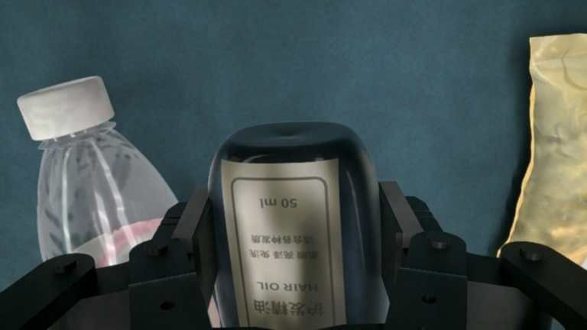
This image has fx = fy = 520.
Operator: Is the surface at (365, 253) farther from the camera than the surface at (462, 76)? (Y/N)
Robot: N
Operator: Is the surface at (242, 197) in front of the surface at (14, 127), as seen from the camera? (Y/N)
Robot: Y
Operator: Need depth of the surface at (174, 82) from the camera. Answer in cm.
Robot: roughly 23.1 centimetres
